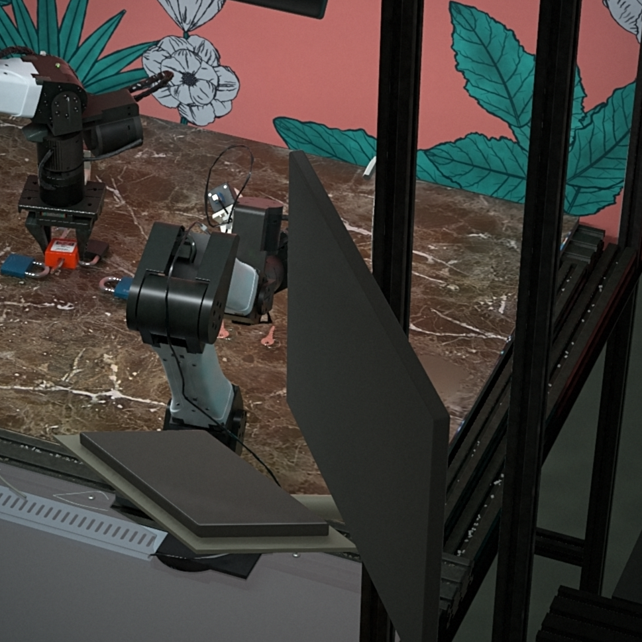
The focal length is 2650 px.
If you measured from the camera, would the dark grey slab at [173, 477] or the spot at pixel [619, 221] be closer? Answer: the dark grey slab at [173, 477]
Compare the depth of the spot at pixel [46, 456] and the spot at pixel [405, 59]. Which is farther? Answer: the spot at pixel [46, 456]
Has the blue padlock at [16, 263] got more than 200 cm of space between it and the camera? Return a boolean. Answer: true
distance from camera to the spot at pixel [115, 84]? Answer: about 381 cm
Find the depth of the spot at pixel [496, 173]. Answer: about 364 cm
